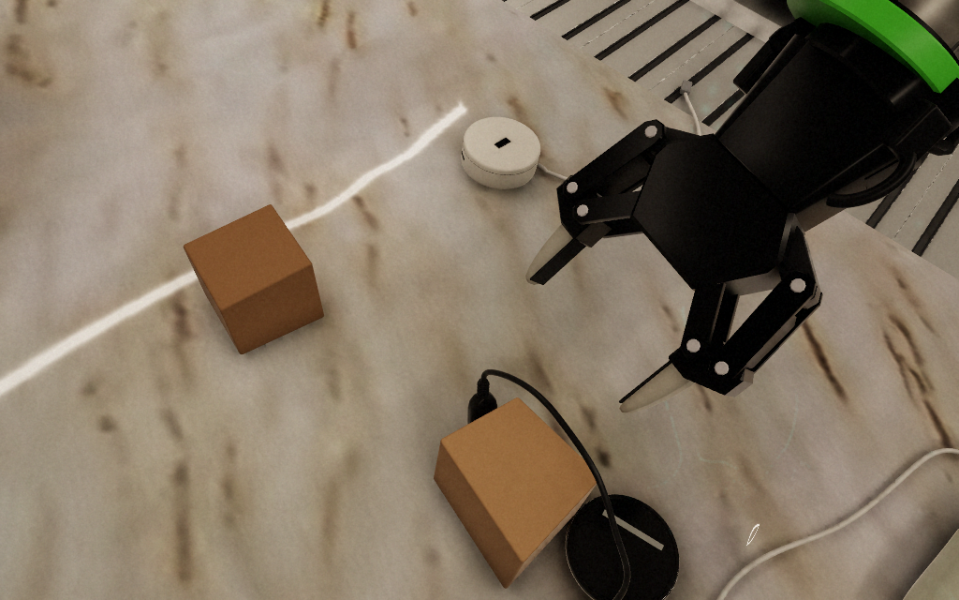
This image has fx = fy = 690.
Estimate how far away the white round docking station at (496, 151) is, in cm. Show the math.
True size ≈ 5.8 cm
Opposite edges: (462, 143), (537, 162)
Apparent size = sqrt((537 - 462)^2 + (162 - 143)^2) = 77 px
Depth = focal length * true size / apparent size = 690 * 5.8 / 77 = 52.0 cm
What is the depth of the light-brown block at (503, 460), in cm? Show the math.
True size ≈ 6.8 cm
Opposite edges: (476, 419), (552, 537)
Apparent size = sqrt((552 - 476)^2 + (537 - 419)^2) = 140 px
Depth = focal length * true size / apparent size = 690 * 6.8 / 140 = 33.5 cm
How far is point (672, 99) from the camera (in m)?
0.633
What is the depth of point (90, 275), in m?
0.441
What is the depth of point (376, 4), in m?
0.650
